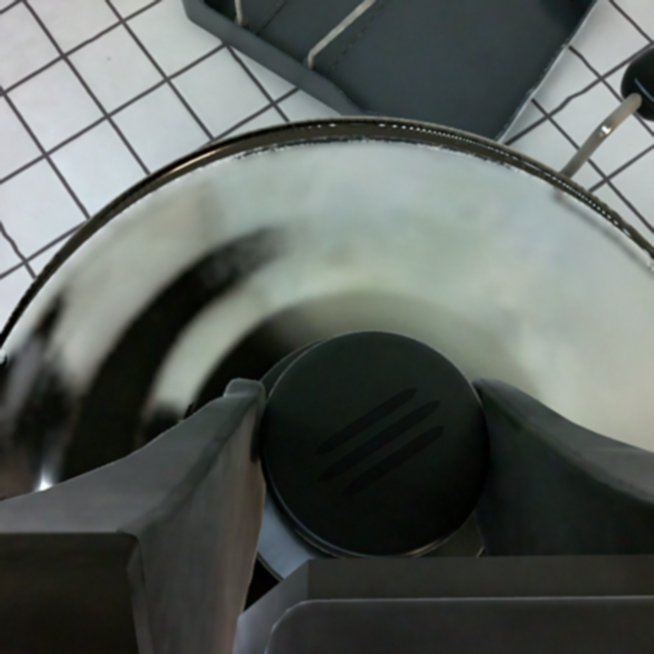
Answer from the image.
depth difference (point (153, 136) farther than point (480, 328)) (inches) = 8.1
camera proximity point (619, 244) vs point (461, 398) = point (461, 398)
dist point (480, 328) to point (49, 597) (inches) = 4.3
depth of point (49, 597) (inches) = 1.7
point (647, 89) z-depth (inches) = 7.1
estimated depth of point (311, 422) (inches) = 3.9
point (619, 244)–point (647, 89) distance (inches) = 2.2
